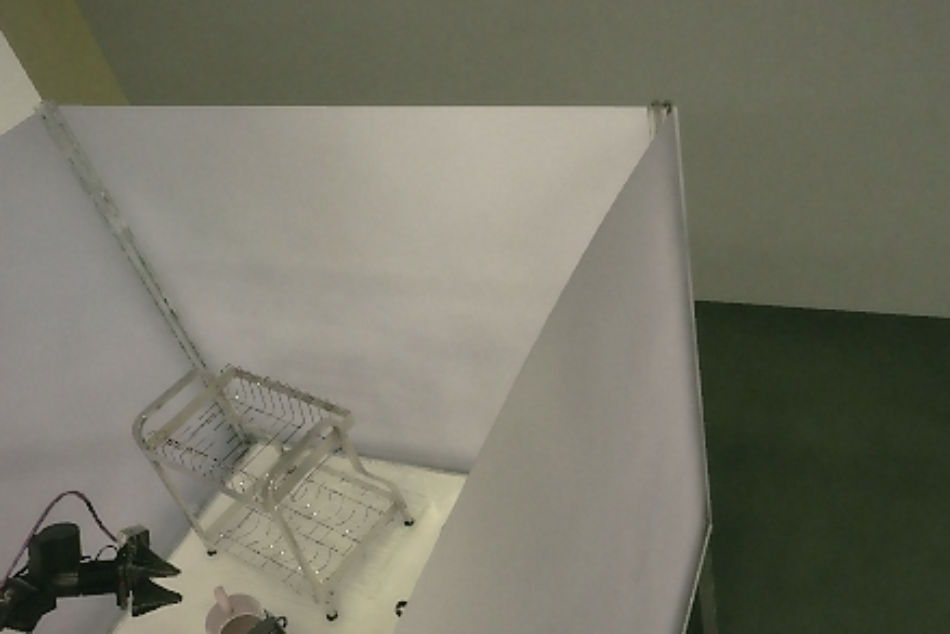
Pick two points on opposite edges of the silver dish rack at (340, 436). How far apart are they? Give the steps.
Physical size: about 52.0 cm
Edges: (166, 391), (363, 552)
Apparent size = sqrt((363 - 166)^2 + (552 - 391)^2) = 254 px
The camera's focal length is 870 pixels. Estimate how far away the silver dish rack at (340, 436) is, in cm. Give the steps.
Distance from the camera = focal length * physical size / apparent size = 870 * 52.0 / 254 = 178.1 cm
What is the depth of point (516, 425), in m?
0.84
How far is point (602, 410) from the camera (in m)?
1.09
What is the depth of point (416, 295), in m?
1.72
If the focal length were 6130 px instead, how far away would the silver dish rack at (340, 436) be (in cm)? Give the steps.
Distance from the camera = focal length * physical size / apparent size = 6130 * 52.0 / 254 = 1255.0 cm
